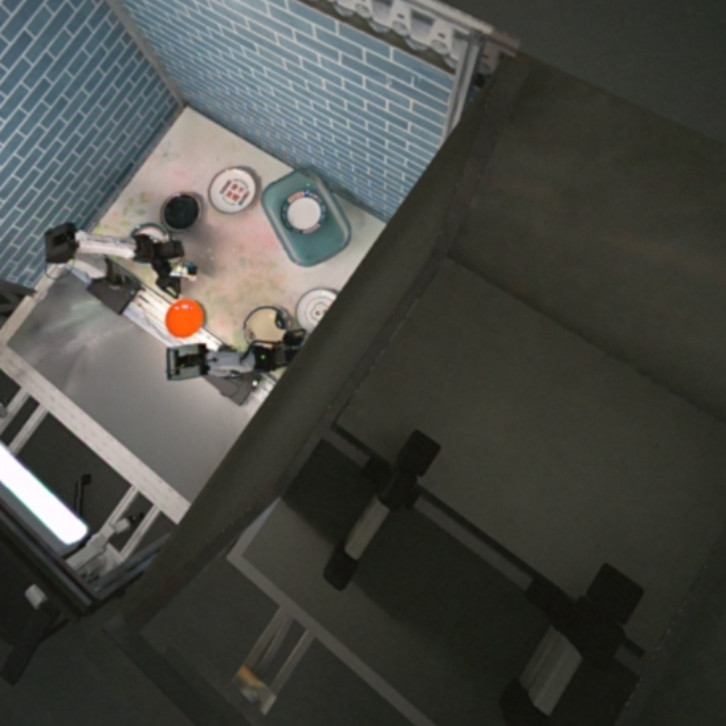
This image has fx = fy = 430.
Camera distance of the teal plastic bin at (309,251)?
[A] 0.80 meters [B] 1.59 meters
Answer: [B]
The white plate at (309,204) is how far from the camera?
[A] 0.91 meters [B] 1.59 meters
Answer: [B]
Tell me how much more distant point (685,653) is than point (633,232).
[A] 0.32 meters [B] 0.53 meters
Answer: [B]
